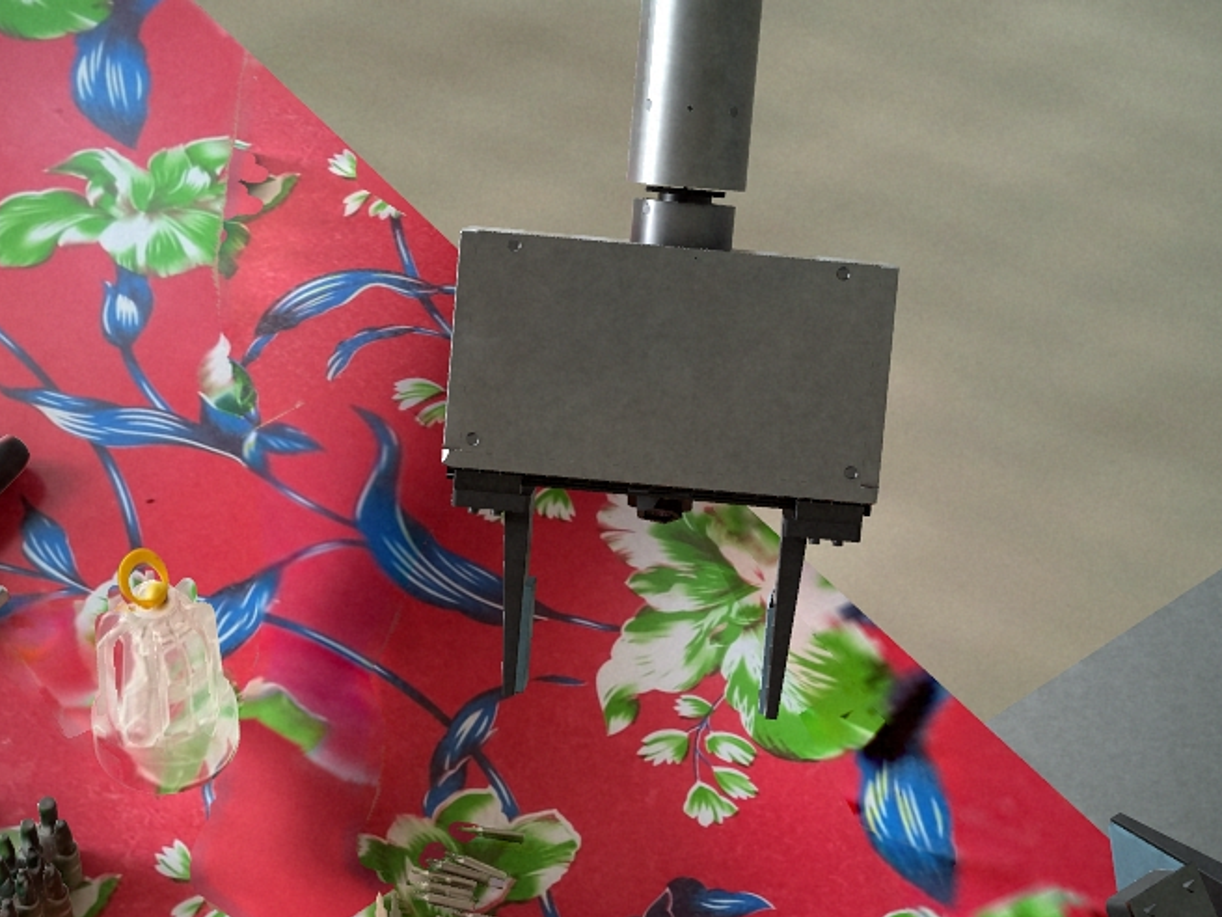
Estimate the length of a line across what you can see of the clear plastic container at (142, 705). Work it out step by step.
Actual span ≈ 4.7 cm
Edges: (98, 670), (223, 670)
Apparent span = 223 - 98 = 125 px
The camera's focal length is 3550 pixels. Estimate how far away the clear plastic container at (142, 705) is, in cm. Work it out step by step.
Depth = focal length · actual span / apparent span = 3550 · 4.7 / 125 = 133.5 cm
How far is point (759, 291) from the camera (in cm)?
122.2
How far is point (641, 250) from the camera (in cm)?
122.1
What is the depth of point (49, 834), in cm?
130.4
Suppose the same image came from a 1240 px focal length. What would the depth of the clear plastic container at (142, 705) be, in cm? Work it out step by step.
Depth = focal length · actual span / apparent span = 1240 · 4.7 / 125 = 46.6 cm
